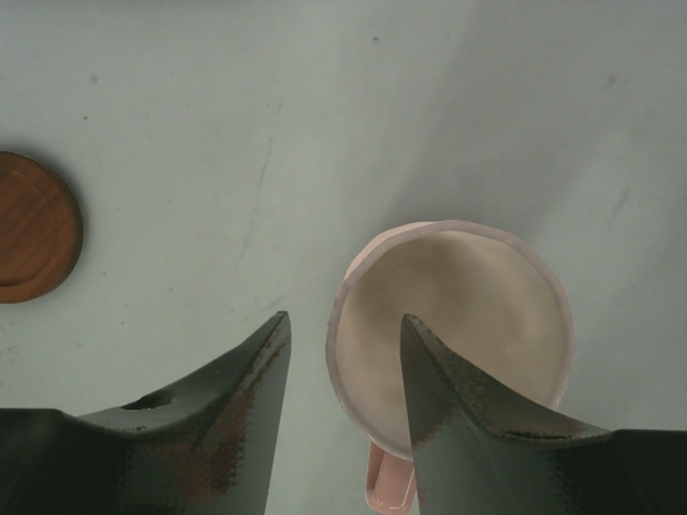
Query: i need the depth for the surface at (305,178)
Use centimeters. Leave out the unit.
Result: 24.9
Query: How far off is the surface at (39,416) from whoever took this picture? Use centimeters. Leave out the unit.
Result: 3.4
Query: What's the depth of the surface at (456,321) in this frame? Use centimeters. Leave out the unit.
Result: 23.9
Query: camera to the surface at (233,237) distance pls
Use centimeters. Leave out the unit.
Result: 25.4
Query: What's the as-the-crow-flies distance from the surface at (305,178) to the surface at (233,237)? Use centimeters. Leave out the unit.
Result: 5.6
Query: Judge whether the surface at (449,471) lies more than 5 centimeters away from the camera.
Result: Yes
